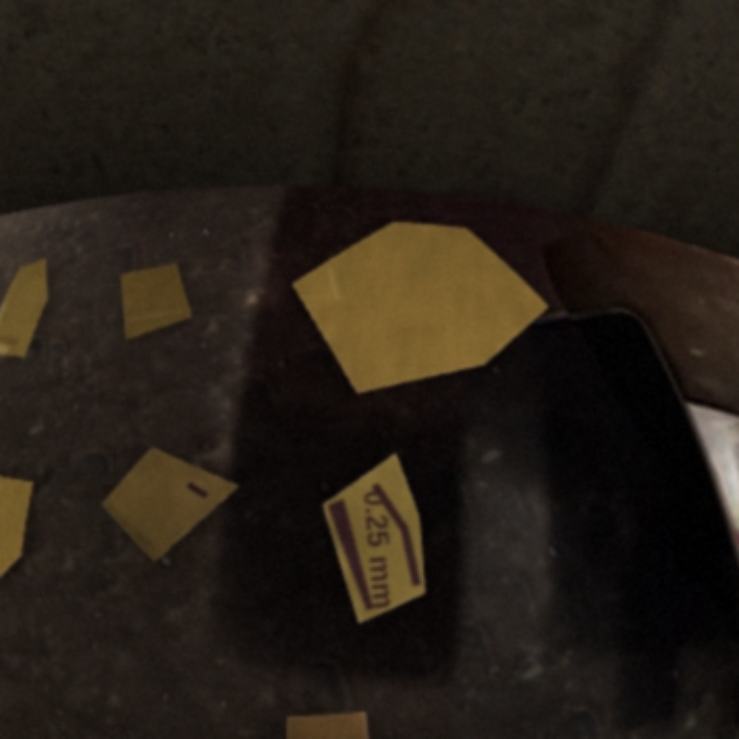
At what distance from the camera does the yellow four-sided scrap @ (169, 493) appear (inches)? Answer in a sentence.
The yellow four-sided scrap @ (169, 493) has a depth from the camera of 4.9 in.
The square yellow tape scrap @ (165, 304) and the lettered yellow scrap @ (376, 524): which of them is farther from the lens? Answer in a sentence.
Between the lettered yellow scrap @ (376, 524) and the square yellow tape scrap @ (165, 304), the one that lies farther from the camera is the square yellow tape scrap.
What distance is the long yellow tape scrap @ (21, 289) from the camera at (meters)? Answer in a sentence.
In this image, the depth of the long yellow tape scrap @ (21, 289) is roughly 0.159 m.
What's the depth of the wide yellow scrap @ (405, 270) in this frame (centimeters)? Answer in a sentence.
Along the camera's viewing axis, the wide yellow scrap @ (405, 270) is 16.0 cm out.
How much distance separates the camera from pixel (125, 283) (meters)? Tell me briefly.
Pixel (125, 283) sits 0.158 m from the camera.
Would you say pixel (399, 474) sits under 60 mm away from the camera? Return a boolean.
false
